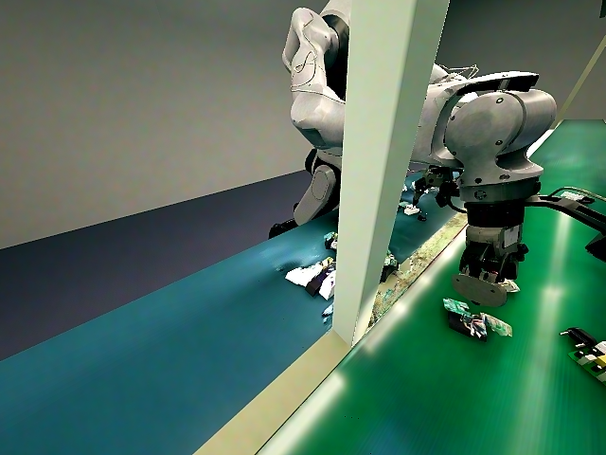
Input: Compute the depth of the surface at (x=404, y=397) in camera coordinates. Report lengths in cm. A rough figure will do. Just the number.
Output: 26
Input: Taking depth into account, what's the distance between the beige edge strip at pixel (x=263, y=427) and the board assembly at pixel (x=473, y=327), in cm? A rough figure will do. Just the number.
Output: 37
Input: What's the z-distance of the beige edge strip at pixel (x=263, y=427) from the camera, in cm? A rough figure will do. Just the number.
Output: 24
